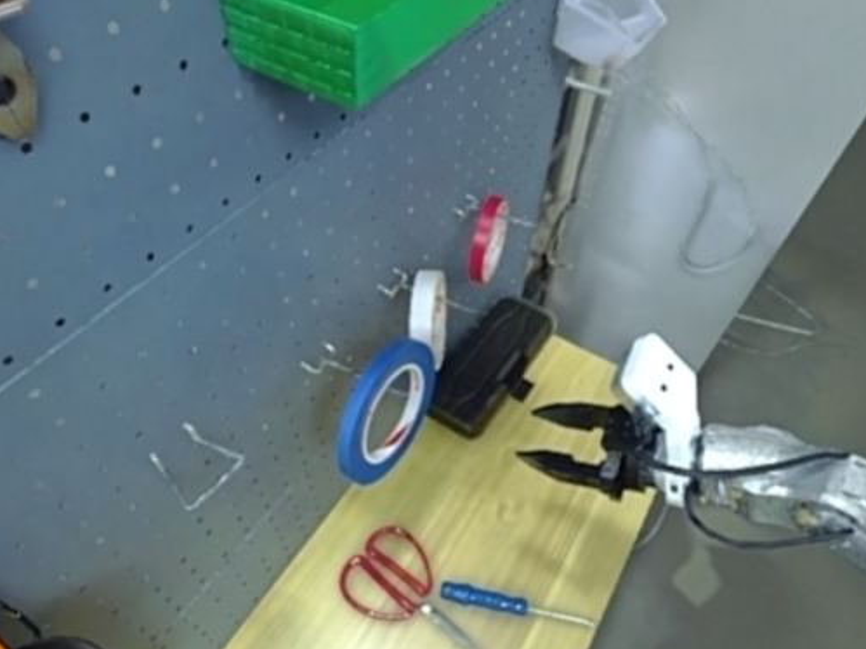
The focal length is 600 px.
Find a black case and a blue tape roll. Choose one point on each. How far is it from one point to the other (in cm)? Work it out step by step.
Black case: at (492, 361), depth ≈ 77.3 cm
Blue tape roll: at (356, 465), depth ≈ 44.5 cm
Difference in the image plane ≈ 14.1 cm
Depth difference = 77.3 - 44.5 = 32.8 cm
Distance = √(difference in the image plane² + depth difference²) = √(14.1² + 32.8²) = 35.7 cm
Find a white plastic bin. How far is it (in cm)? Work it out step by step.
Position in the image: (610, 39)
Edges: (559, 7), (655, 34)
Size in the image = √((655 - 559)² + (34 - 7)²) = 100 px
Actual size ≈ 10.0 cm
Depth = focal length × actual size / size in the image = 600 × 10.0 / 100 = 60.0 cm
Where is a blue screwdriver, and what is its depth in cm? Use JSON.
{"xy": [462, 590], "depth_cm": 60.5}
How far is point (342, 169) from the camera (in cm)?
40.0
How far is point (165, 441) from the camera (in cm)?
36.7
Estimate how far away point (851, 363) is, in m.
1.591
